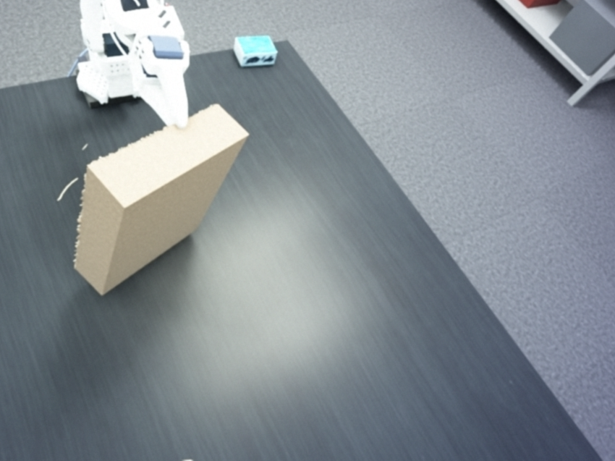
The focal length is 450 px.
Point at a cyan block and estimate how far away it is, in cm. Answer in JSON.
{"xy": [260, 51], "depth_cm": 88.5}
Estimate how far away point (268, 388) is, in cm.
59.4
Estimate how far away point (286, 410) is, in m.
0.586
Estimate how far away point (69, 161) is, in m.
0.695
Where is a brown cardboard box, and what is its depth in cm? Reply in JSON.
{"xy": [145, 196], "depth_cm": 40.8}
